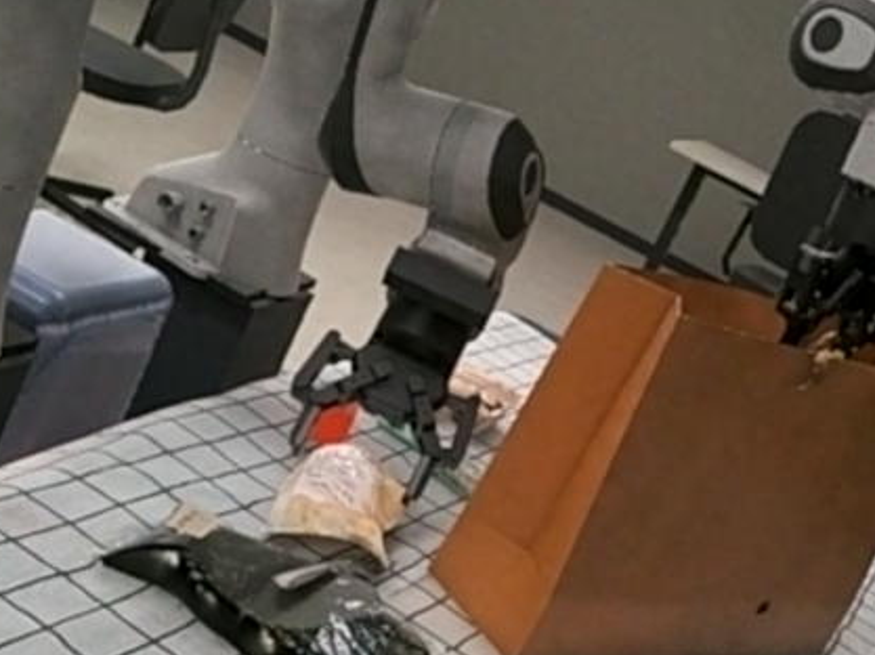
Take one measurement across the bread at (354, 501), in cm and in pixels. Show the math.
Real size: about 9.1 cm
Edge pixels: (287, 479), (400, 516)
Size in pixels = sqrt((400 - 287)^2 + (516 - 479)^2) = 119 px
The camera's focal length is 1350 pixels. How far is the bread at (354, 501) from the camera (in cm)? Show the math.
Distance = focal length * real size / size in pixels = 1350 * 9.1 / 119 = 103.2 cm
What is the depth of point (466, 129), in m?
1.080
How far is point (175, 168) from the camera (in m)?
1.450
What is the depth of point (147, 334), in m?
1.302
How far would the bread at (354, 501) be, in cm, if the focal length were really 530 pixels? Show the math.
Distance = focal length * real size / size in pixels = 530 * 9.1 / 119 = 40.5 cm
